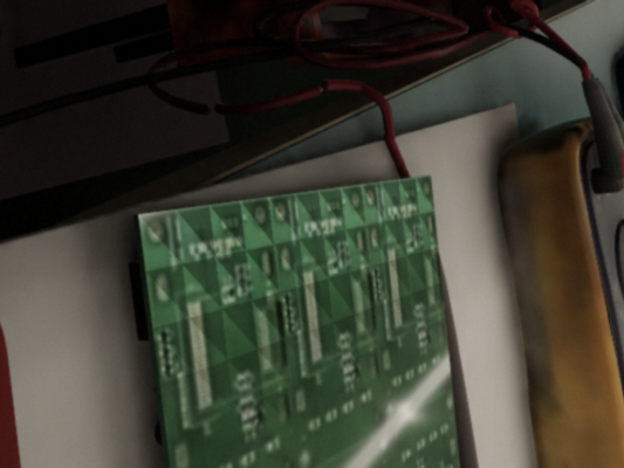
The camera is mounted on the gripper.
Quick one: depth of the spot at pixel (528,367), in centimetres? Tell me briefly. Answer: The spot at pixel (528,367) lies at roughly 36.4 cm from the camera.
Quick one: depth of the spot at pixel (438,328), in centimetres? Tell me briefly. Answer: The spot at pixel (438,328) lies at roughly 27.6 cm from the camera.
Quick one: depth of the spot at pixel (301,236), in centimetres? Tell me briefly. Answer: The spot at pixel (301,236) lies at roughly 21.9 cm from the camera.
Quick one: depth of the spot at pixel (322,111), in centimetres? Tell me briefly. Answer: The spot at pixel (322,111) lies at roughly 29.3 cm from the camera.
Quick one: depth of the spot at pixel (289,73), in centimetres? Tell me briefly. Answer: The spot at pixel (289,73) lies at roughly 144.3 cm from the camera.
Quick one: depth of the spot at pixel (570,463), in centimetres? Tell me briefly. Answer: The spot at pixel (570,463) lies at roughly 35.6 cm from the camera.
